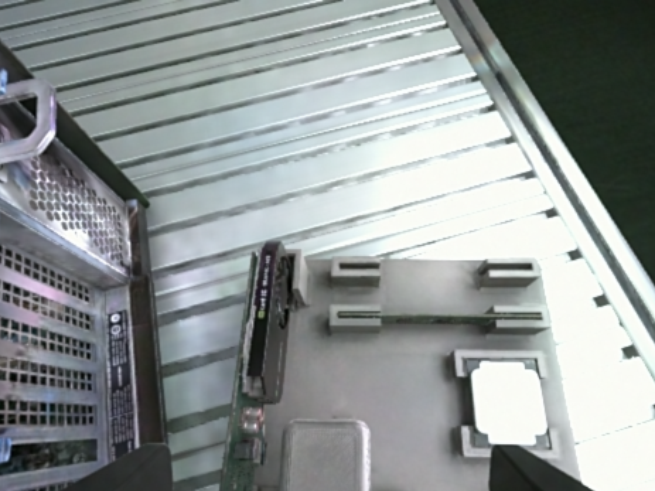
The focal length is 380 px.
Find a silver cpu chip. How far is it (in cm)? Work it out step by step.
Position in the image: (514, 399)
Edges: (471, 407), (541, 399)
Apparent size = √((541 − 471)² + (407 − 399)²) = 70 px
Real size ≈ 4.5 cm
Distance from the camera = focal length × real size ÷ apparent size = 380 × 4.5 ÷ 70 = 24.4 cm
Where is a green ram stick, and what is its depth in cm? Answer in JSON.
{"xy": [488, 319], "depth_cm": 25.3}
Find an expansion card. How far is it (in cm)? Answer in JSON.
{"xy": [261, 337], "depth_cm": 19.9}
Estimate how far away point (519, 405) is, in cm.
23.9
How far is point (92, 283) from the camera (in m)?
0.27
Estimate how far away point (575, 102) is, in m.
1.41
